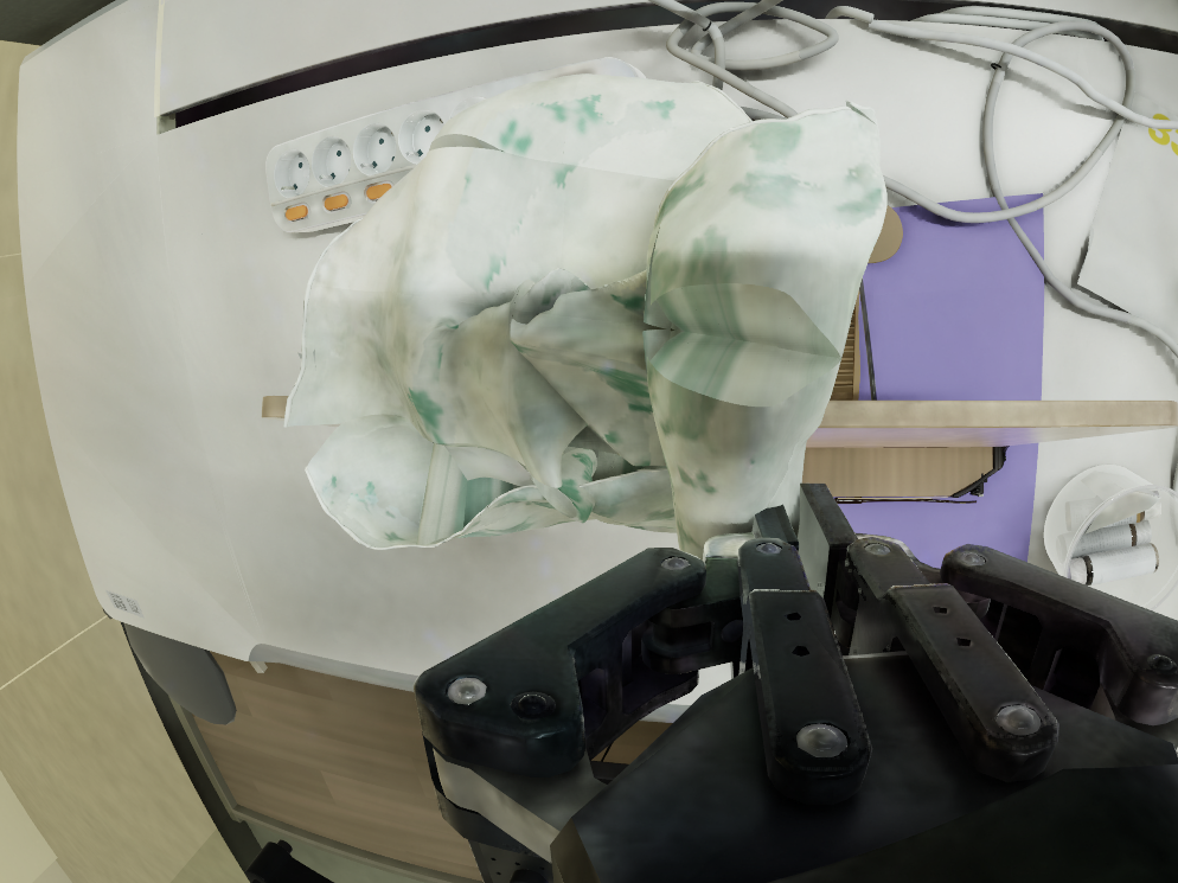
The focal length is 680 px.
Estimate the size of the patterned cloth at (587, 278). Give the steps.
Real size ≈ 13.9 cm
Opposite edges: (571, 521), (601, 74)
Size in pixels = sqrt((601 - 571)^2 + (521 - 74)^2) = 448 px
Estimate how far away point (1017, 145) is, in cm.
41.5
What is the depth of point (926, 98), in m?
0.418
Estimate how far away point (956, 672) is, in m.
0.078
